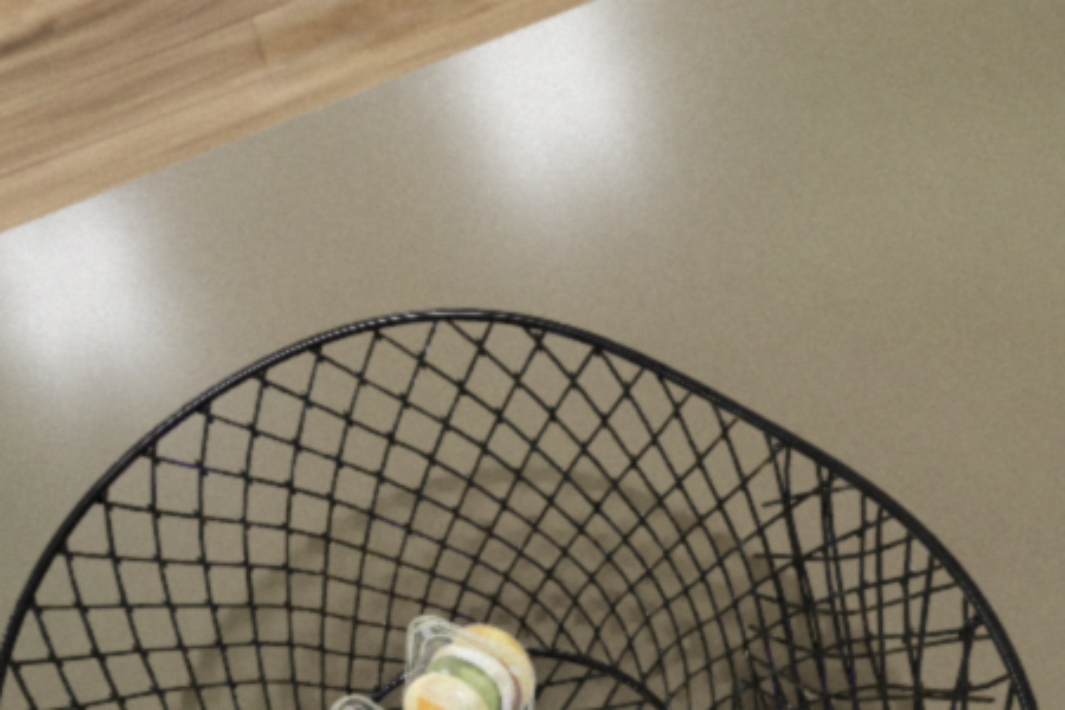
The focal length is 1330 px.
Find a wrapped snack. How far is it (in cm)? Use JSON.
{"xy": [455, 687], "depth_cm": 31.7}
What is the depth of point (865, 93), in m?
0.438
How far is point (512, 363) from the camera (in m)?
0.410
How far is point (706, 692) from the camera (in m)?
0.340
